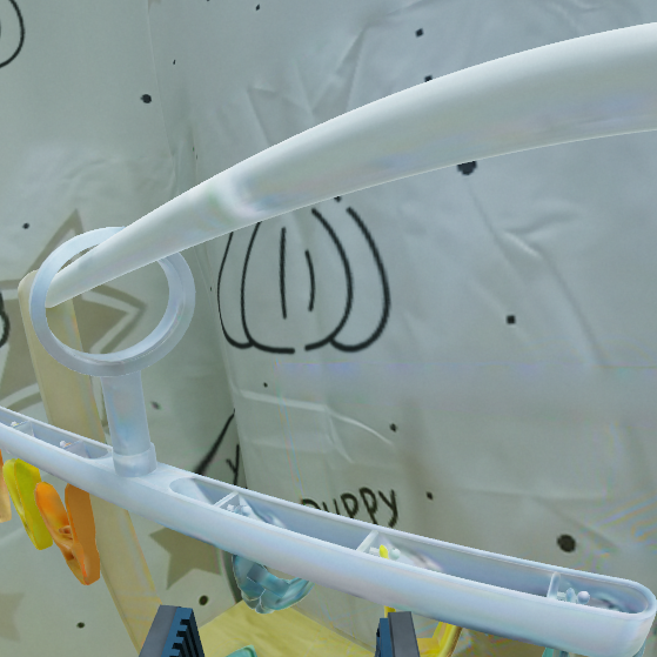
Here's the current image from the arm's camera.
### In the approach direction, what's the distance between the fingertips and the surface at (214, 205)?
About 1.9 cm, forward only.

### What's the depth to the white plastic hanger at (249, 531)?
The white plastic hanger at (249, 531) sits about 15.8 cm away.

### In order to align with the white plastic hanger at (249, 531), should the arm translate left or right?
Should be left.

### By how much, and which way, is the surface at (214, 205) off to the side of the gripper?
1.2 cm to the left to line up with the surface at (214, 205).

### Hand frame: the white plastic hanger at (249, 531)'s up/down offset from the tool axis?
It's 0.4 cm up.

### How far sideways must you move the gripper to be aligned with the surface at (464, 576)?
Maybe 5.2 cm to the right.

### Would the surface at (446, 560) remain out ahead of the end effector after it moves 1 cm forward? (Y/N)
Y.

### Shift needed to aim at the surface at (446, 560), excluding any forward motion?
You'd go 4.7 cm to the right and 0.4 cm up.

